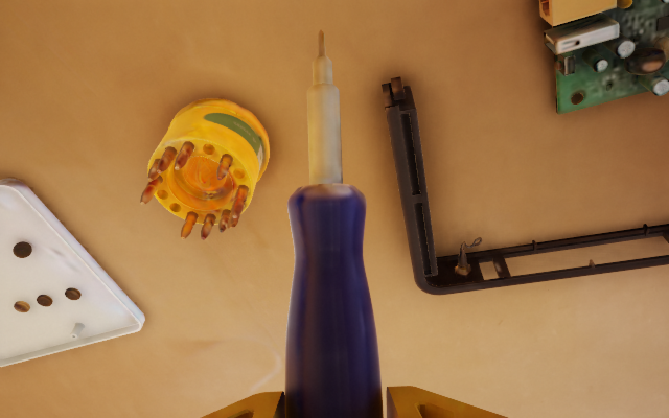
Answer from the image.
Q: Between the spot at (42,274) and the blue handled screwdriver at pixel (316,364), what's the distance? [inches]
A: It comes to 9.5 inches.
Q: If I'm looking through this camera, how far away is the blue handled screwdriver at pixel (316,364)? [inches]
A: Depth: 3.3 inches.
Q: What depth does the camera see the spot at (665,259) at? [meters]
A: Somewhere near 0.222 meters.
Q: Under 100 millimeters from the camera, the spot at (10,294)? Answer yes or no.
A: No
